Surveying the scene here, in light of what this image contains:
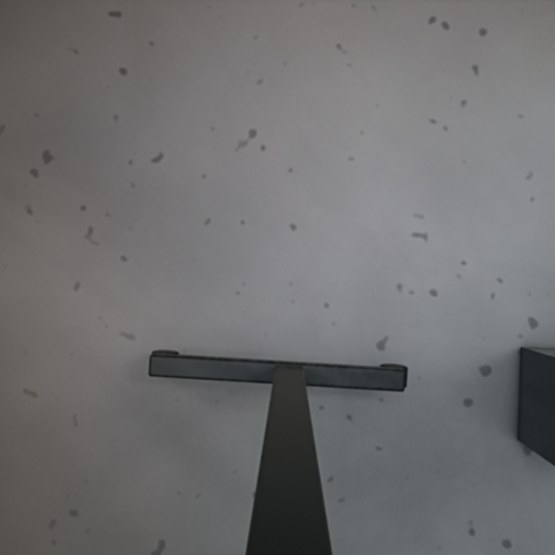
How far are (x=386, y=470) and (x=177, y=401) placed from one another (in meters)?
0.335

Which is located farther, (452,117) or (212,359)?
(452,117)

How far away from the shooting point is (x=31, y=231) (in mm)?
962

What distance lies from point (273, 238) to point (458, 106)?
344mm

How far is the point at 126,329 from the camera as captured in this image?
0.959 metres

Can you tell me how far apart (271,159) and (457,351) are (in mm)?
404

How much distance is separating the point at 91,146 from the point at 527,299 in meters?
0.700

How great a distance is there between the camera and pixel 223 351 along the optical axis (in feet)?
3.138

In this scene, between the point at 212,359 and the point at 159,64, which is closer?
the point at 212,359

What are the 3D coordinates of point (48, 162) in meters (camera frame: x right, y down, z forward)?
(-0.350, -0.175, 0.962)

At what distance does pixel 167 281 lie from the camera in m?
0.958

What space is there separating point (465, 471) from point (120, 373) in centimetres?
54.3

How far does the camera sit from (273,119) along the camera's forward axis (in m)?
0.956

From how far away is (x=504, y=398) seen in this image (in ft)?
3.112

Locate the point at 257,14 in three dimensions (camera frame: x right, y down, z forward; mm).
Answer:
(-31, -400, 957)

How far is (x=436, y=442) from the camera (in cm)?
95.0

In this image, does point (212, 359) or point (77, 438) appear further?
point (77, 438)

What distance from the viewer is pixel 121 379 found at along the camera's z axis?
959 mm

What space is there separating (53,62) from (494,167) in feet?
2.262

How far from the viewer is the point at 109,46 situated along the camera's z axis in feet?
3.152

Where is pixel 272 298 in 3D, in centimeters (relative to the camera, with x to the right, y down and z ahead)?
(-0.8, 3.3, 95.5)
